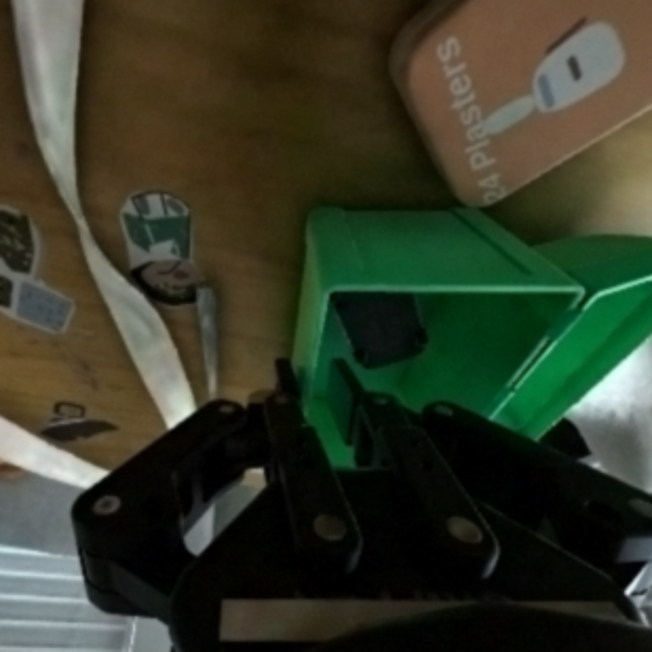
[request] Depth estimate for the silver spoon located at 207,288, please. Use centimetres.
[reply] 16.6
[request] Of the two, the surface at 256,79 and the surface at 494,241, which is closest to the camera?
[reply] surface at 256,79
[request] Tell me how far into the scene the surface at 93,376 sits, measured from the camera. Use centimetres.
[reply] 20.3
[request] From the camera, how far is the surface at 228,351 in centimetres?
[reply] 20.7
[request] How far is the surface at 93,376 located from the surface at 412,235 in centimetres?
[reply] 19.3
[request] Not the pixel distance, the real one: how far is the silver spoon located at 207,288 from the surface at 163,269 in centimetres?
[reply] 2.3
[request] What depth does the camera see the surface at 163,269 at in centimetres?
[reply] 16.4
